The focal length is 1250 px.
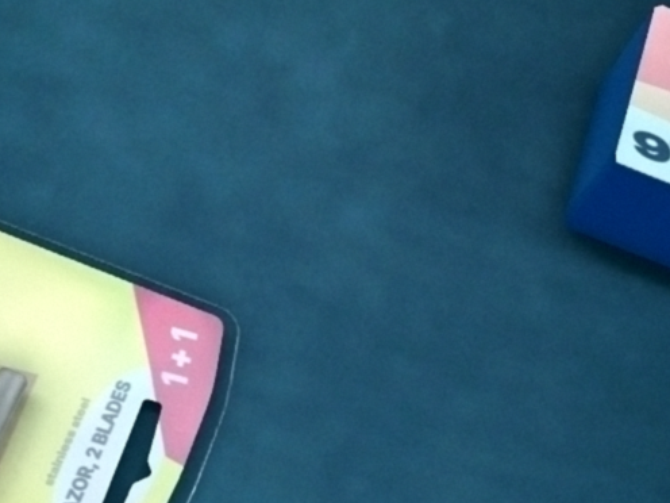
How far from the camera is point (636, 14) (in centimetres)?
41.0

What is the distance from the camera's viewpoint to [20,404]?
1.106 ft

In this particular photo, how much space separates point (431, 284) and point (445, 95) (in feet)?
0.206

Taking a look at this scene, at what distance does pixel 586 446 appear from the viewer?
359 mm

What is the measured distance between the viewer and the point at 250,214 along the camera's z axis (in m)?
0.371

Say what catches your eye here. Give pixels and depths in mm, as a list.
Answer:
- yellow razor package [42, 383]: 340 mm

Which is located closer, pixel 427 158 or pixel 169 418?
pixel 169 418

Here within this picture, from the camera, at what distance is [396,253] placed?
0.372 metres

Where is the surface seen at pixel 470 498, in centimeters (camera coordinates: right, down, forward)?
(3.8, 6.9, 35.0)

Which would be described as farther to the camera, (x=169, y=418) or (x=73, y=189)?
(x=73, y=189)

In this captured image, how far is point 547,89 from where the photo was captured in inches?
15.61

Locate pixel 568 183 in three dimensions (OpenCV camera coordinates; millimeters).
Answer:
(72, -21, 386)

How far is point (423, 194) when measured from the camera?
0.380 m

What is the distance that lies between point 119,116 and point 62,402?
9.1 centimetres

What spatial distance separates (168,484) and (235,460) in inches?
0.84

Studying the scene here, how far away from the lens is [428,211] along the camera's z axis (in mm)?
378

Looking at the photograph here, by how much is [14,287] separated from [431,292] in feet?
0.396
